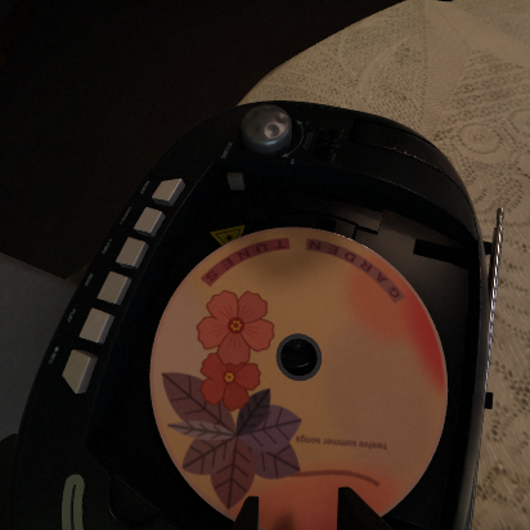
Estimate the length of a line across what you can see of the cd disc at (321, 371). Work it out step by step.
Actual span ≈ 11.8 cm
Opposite edges: (162, 440), (433, 324)
Apparent span = √((433 − 162)² + (440 − 324)²) = 295 px
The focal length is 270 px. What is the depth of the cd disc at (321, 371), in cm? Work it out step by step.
Distance from the camera = focal length × actual span / apparent span = 270 × 11.8 / 295 = 10.8 cm
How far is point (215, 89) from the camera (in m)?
1.52
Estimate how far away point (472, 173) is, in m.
0.28
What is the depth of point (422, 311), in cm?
11.8
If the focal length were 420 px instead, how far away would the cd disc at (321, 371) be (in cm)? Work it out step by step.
Distance from the camera = focal length × actual span / apparent span = 420 × 11.8 / 295 = 16.8 cm
